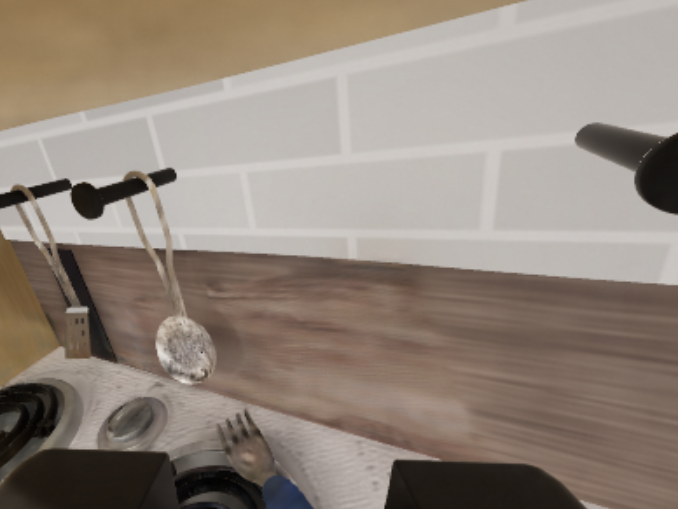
1. nearer the camera? the hanging strainer ladle near (184, 376) or the point at (470, 2)
The point at (470, 2).
2. Please identify which of the point at (187, 27) and the point at (336, 441) is nearest the camera.
The point at (187, 27).
3. From the hanging slotted turner near (76, 310), how far is the point at (336, 441)?
219 mm.
4. From this vantage point, how far off is the hanging slotted turner near (76, 310)?
209 mm.
